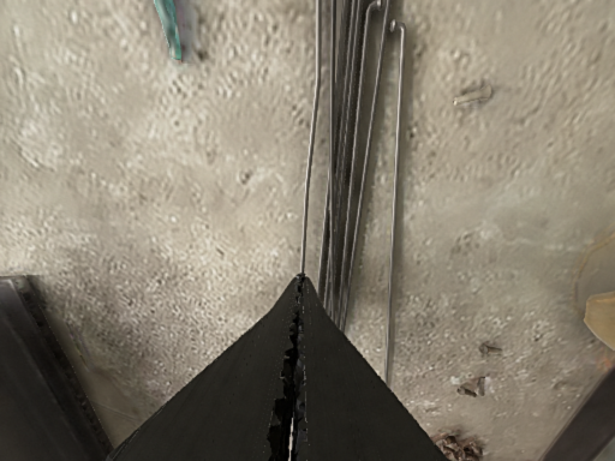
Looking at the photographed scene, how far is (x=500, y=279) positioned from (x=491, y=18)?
0.367ft

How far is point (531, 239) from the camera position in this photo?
0.326 ft

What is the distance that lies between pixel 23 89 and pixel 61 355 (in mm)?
151

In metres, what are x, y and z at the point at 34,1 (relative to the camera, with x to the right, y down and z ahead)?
(-0.109, -0.091, 0.082)

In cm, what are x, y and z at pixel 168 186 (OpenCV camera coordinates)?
(-6.8, -2.1, 10.1)

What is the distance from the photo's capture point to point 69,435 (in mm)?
144

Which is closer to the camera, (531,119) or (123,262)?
(531,119)

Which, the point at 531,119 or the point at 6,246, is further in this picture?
the point at 6,246

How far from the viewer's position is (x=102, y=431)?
0.15 m

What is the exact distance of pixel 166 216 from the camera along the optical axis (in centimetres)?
10.5

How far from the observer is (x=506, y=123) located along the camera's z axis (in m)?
0.09

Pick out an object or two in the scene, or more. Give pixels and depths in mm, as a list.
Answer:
- straight spoke (338, 87): 83 mm
- turquoise scrap (165, 9): 76 mm

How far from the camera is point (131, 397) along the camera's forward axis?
0.14 metres

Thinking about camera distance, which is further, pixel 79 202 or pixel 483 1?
pixel 79 202

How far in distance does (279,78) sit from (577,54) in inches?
4.52

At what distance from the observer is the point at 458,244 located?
0.10 metres

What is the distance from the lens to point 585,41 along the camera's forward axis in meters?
0.08

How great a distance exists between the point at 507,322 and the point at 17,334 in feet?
0.92
